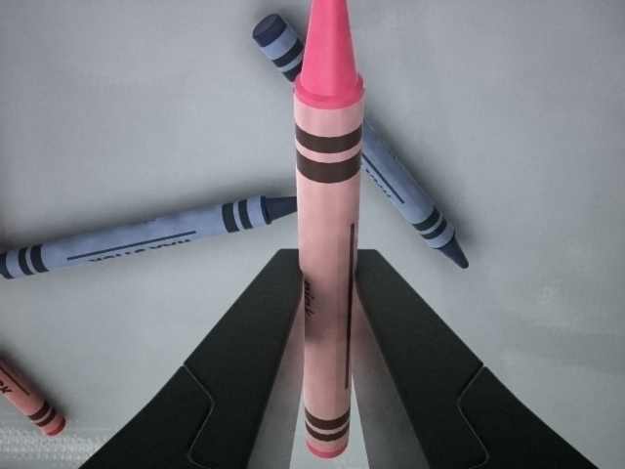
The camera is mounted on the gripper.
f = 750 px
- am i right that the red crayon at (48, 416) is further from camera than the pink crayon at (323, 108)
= Yes.
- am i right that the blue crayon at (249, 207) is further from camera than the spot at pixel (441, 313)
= No.
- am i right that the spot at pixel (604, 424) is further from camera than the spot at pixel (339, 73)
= Yes.
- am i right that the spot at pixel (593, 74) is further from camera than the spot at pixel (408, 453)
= Yes.
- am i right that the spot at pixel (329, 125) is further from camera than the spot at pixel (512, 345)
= No.
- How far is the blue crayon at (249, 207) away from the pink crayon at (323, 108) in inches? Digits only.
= 4.6
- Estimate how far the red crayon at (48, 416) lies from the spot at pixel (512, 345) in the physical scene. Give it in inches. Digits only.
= 6.3
